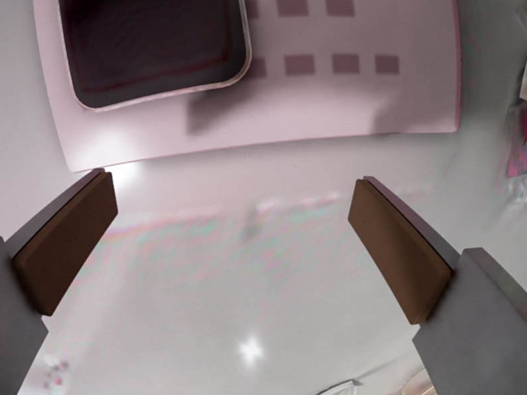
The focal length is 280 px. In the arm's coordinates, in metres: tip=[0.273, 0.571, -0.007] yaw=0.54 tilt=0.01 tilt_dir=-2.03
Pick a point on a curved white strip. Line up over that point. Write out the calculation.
Curved white strip: at (525, 95)
Where the gripper would land: (235, 146)
Error right in the image ≈ 0.185 m
Error up in the image ≈ 0.060 m
Image right, in the arm's axes = (cos(yaw), sin(yaw)) = (cos(0.54), sin(0.54)) = (0.858, 0.514)
Image up, in the arm's axes = (-sin(yaw), cos(yaw)) = (-0.514, 0.858)
Move = error right * image right + error up * image up = 0.185 * (0.858, 0.514) + 0.060 * (-0.514, 0.858) = (0.128, 0.147) m
Target = tip + move = (0.273, 0.571) + (0.128, 0.147) = (0.401, 0.718) m
Length of the move = sqrt(0.128^2 + 0.147^2) = 0.195 m
Lined up to begin with (within 0.02 m)? 0.195 >= 0.02, so no
